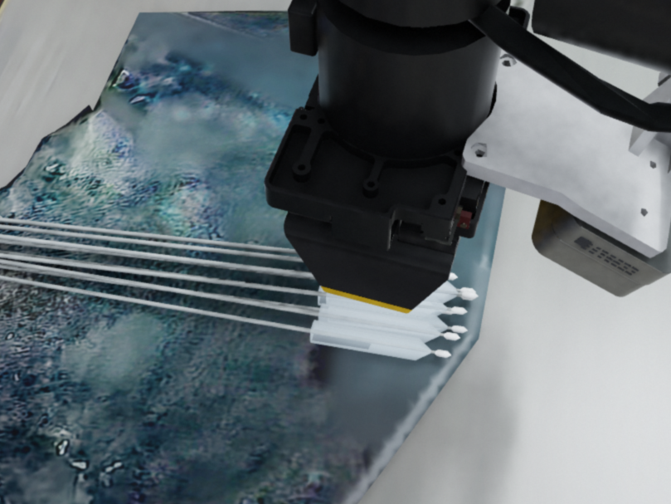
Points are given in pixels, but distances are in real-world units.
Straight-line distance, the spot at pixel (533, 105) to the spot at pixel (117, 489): 8.8 inches.
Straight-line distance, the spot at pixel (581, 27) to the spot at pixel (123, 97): 13.0 inches.
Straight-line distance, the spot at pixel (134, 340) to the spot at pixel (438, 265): 6.5 inches.
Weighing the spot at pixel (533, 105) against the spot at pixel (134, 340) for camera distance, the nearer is the spot at pixel (533, 105).
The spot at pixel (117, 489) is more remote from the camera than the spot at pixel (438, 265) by 2.5 inches.
